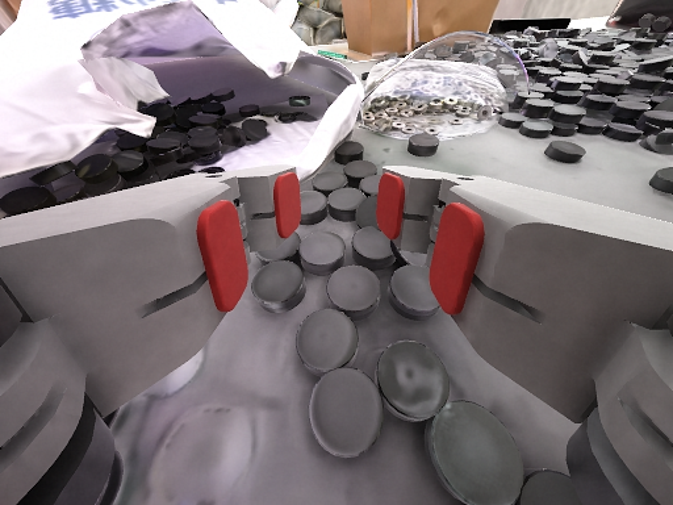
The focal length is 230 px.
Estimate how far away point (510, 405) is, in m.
0.12
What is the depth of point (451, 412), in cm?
10.5
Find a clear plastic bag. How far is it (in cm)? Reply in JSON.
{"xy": [460, 80], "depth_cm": 36.9}
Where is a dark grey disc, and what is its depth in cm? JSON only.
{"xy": [321, 347], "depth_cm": 12.6}
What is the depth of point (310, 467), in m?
0.10
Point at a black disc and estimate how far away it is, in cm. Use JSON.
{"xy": [559, 147], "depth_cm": 25.5}
